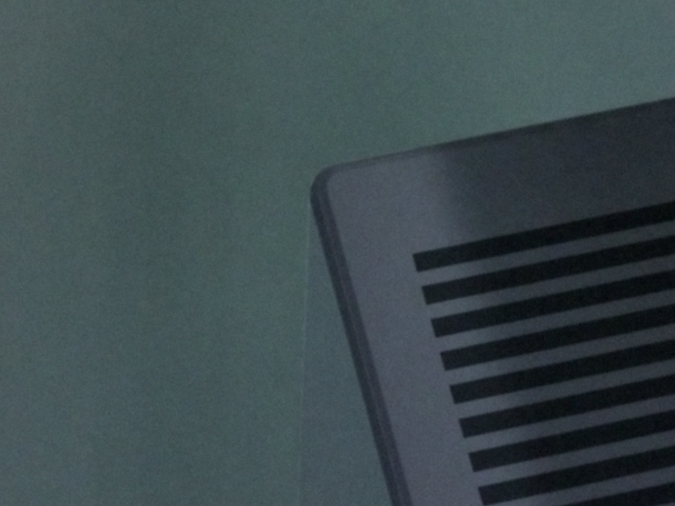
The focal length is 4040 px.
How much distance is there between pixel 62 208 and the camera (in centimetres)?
145.0

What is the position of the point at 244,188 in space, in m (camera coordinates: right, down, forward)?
(-0.033, -0.023, 1.456)

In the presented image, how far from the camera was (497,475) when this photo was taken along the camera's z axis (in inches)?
37.10

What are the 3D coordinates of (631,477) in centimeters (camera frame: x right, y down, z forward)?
(6.9, 5.2, 94.3)

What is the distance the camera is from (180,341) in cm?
142.7

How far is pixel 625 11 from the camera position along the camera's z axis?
1495 mm

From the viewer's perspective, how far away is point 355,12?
4.894 ft

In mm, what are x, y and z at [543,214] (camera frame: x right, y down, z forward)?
(50, -9, 975)

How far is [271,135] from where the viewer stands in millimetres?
1467

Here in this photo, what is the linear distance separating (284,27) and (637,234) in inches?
20.83

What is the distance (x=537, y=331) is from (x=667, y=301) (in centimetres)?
3.2

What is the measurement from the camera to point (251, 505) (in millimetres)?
1398

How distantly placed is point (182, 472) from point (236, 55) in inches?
6.67

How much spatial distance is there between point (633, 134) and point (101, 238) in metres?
0.486

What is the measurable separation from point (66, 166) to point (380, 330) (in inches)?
20.20

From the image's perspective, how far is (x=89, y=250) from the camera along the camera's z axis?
1.443m

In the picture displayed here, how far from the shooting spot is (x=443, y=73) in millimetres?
1481

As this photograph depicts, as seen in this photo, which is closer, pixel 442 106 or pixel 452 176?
pixel 452 176

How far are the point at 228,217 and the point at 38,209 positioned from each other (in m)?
0.068

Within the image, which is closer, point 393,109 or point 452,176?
point 452,176
